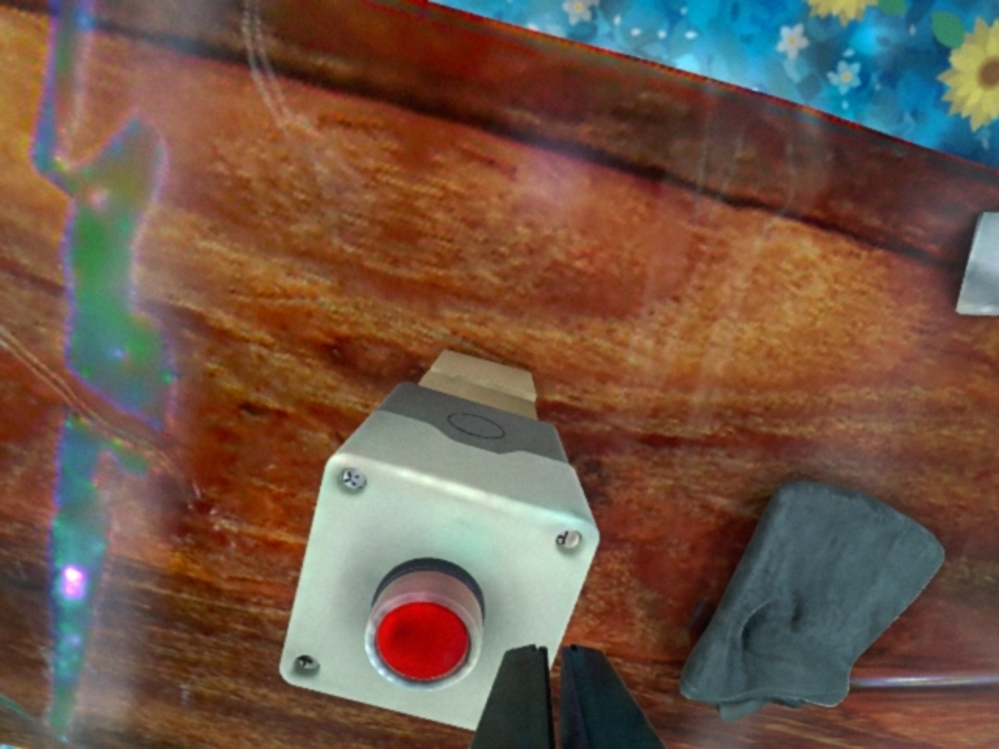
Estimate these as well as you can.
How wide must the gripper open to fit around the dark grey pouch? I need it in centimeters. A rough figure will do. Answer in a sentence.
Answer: To fit around the dark grey pouch, the fingers should spread 11 cm.
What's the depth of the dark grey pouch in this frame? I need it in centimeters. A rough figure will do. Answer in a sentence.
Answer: Looking through the camera, the dark grey pouch is about 32 cm away.
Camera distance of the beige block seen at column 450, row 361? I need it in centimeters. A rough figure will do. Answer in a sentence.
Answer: Seen from the camera, the beige block seen at column 450, row 361 lies at a depth of 28 cm.
